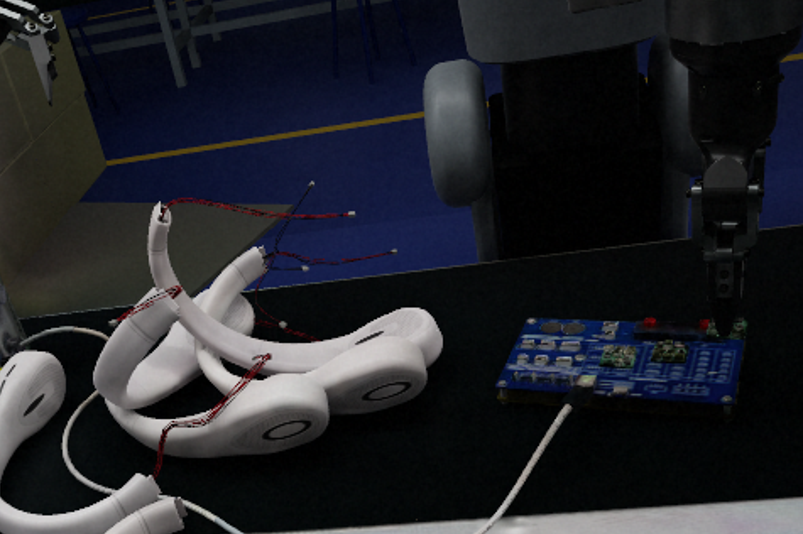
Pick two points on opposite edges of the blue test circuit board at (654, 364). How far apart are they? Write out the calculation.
True span ≈ 16.6 cm
Opposite edges: (510, 353), (740, 372)
Span in the image = √((740 - 510)² + (372 - 353)²) = 231 px
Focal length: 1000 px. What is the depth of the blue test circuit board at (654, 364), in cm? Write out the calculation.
Distance from the camera = focal length × true span / span in the image = 1000 × 16.6 / 231 = 71.9 cm
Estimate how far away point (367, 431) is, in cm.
76.5
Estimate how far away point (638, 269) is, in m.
0.890
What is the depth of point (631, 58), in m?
0.888
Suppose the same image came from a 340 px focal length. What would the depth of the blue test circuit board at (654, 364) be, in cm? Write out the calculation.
Distance from the camera = focal length × true span / span in the image = 340 × 16.6 / 231 = 24.4 cm
